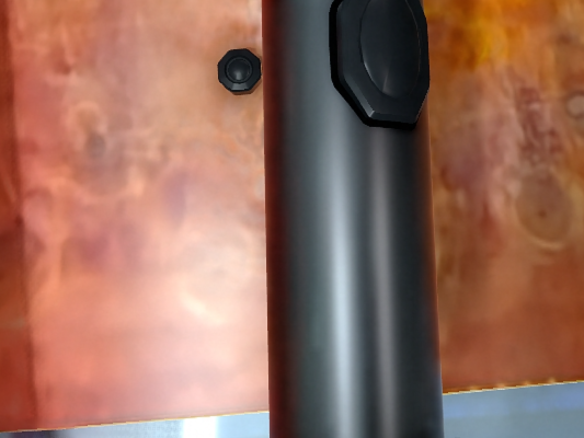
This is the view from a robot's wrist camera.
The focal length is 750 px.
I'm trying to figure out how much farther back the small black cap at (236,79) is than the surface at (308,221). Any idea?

0.138 m

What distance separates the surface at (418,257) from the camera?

0.105 m

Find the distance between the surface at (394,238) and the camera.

0.103 m

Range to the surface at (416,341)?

0.103 m

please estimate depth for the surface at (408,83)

0.105 m

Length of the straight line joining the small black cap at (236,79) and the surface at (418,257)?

0.151 m

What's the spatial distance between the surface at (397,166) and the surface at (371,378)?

0.029 m

